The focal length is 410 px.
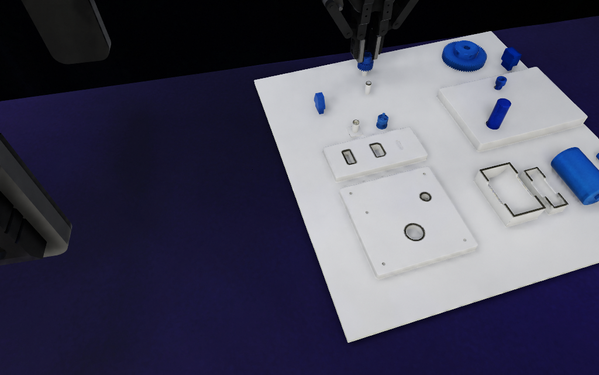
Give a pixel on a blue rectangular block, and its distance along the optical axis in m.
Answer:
(509, 61), 0.585 m

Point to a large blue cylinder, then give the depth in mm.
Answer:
[584, 169], 448 mm

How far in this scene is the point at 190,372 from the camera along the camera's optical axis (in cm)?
36.9

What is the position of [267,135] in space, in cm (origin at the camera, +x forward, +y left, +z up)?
(54.1, 4.2, 6.8)

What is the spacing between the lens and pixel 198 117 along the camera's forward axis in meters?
0.563

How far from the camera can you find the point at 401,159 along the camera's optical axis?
1.612 feet

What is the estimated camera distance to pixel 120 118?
565 mm

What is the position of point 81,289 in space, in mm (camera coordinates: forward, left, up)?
(419, 220, -102)

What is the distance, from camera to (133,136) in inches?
21.44

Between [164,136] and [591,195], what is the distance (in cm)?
50.3

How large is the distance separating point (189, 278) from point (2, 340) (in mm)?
178

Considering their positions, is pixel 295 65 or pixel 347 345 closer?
pixel 347 345

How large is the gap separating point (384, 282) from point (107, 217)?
313mm

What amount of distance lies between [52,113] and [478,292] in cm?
57.9

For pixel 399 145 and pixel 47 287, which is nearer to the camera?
pixel 47 287

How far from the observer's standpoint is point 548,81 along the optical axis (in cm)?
56.0

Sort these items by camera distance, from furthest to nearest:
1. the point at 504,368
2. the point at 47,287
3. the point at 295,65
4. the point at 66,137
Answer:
the point at 295,65
the point at 66,137
the point at 47,287
the point at 504,368

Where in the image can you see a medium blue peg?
(498,114)

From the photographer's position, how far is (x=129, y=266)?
17.01 inches

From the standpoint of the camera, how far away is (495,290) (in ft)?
1.317
